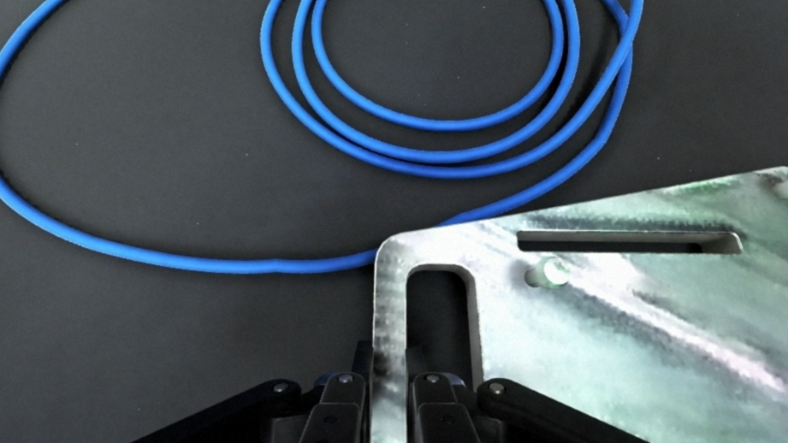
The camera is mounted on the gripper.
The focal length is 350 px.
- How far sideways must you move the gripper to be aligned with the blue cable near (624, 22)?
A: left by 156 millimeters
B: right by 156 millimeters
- B
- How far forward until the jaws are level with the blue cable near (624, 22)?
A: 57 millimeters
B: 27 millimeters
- A
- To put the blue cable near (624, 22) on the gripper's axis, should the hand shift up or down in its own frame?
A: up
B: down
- A
